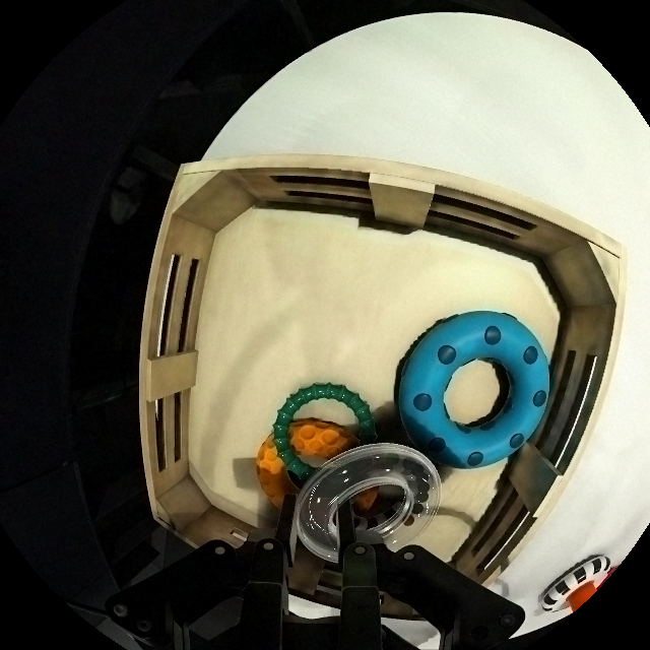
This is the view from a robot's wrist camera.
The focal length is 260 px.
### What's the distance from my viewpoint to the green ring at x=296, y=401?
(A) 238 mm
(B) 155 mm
(B)

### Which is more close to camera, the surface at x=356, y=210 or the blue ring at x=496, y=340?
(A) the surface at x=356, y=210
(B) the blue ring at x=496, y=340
(B)

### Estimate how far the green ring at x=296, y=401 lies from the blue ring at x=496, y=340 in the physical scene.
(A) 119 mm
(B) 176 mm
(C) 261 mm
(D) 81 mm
(A)

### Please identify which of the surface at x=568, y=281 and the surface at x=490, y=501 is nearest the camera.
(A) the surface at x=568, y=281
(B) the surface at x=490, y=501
(A)

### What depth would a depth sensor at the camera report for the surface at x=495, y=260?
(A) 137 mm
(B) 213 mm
(A)

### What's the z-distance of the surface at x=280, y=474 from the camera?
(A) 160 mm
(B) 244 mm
(A)

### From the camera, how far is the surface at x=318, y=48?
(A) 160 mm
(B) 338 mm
(A)

